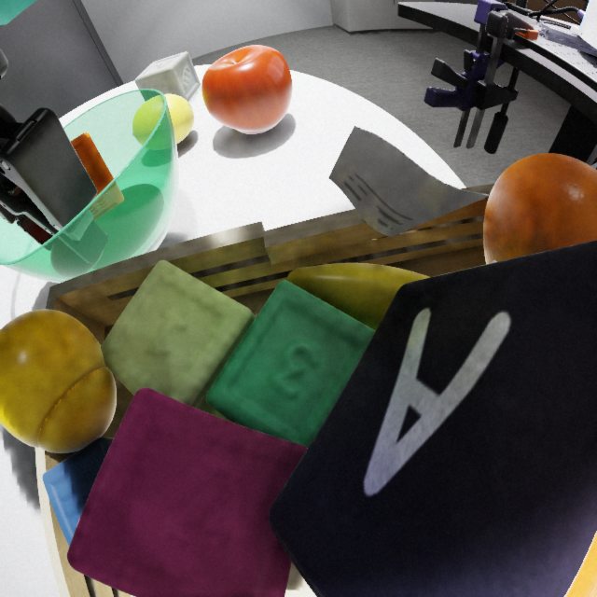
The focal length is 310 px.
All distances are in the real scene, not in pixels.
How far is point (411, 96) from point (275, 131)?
5.665 feet

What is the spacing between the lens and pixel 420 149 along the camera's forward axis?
8.32 inches

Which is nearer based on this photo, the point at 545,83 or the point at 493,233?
the point at 493,233

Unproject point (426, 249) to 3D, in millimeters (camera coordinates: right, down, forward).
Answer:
(72, -27, 160)

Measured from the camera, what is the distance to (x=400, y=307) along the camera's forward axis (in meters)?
0.07

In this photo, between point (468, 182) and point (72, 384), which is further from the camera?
point (468, 182)

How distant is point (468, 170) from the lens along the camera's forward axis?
1.15 m

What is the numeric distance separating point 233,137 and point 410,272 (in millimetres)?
208

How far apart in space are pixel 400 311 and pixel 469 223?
0.11 metres

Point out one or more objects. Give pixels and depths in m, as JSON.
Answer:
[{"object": "yellow orange fruit", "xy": [38, 367], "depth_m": 0.077}, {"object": "red apple", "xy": [250, 98], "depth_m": 0.191}]

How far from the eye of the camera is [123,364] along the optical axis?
0.349 ft

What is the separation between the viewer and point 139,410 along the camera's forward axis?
0.07m

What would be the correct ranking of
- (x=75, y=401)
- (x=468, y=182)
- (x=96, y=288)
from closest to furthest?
(x=75, y=401) → (x=96, y=288) → (x=468, y=182)

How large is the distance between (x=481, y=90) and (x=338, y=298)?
15.17 inches

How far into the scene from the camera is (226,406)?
0.319ft

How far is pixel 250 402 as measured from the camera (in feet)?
0.32

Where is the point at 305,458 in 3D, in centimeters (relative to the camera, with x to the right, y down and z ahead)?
(0.2, 3.5, 6.2)

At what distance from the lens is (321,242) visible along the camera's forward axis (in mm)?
132
